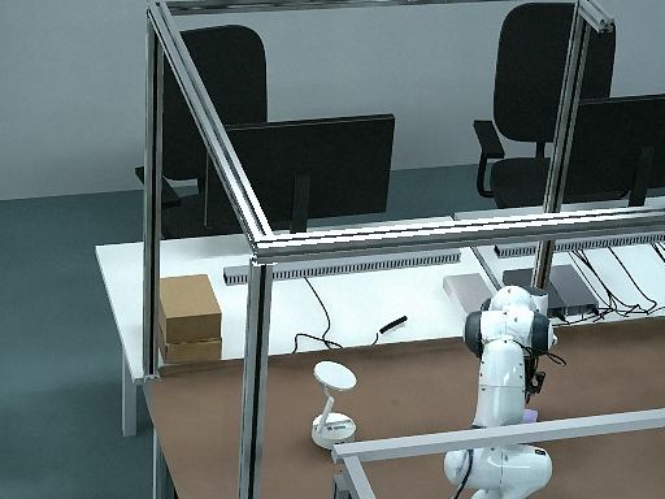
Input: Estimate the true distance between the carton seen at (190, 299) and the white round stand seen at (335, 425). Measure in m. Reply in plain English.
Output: Just about 0.6 metres.
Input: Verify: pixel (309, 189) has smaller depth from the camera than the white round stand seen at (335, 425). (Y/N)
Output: N
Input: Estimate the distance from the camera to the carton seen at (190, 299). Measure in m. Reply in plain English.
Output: The carton seen at (190, 299) sits about 4.8 metres away.
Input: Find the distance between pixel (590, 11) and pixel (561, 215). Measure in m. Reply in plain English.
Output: My estimate is 1.2 metres.
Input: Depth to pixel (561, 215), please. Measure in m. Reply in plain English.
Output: The depth is 3.4 metres.
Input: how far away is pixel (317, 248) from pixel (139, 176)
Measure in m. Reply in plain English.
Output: Looks like 2.7 metres.
